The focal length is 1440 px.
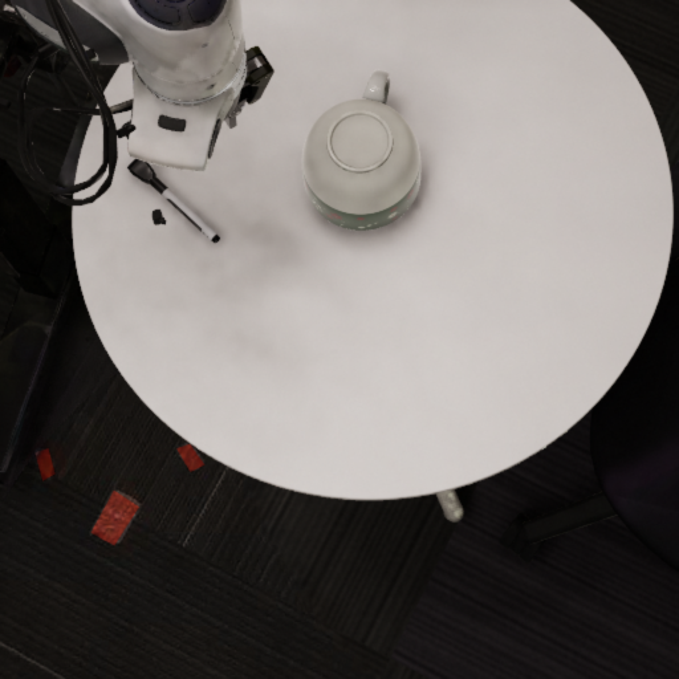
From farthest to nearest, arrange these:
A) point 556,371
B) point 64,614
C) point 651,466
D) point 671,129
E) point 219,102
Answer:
point 671,129 > point 64,614 > point 651,466 > point 556,371 > point 219,102

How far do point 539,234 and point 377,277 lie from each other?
0.550 feet

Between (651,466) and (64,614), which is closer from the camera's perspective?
(651,466)

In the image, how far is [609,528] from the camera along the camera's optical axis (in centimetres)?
208.0

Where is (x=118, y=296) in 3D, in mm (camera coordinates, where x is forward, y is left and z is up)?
(1436, 221, 43)

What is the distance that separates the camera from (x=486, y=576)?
6.787 ft

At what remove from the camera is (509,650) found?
2.039 meters

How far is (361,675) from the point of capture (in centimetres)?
203.8

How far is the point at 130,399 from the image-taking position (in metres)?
2.160

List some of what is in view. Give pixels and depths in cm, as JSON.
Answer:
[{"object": "mug", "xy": [350, 145], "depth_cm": 137.1}]

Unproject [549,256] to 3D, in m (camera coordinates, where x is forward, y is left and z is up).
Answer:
(1.428, -0.209, 0.082)

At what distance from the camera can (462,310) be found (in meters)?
1.417

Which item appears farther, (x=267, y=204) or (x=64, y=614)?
(x=64, y=614)

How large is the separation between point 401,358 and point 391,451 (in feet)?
0.304

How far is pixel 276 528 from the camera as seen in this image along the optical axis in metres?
2.099

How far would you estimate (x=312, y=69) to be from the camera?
149.1 cm

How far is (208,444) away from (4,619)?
0.831 metres

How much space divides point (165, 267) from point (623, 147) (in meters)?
0.479
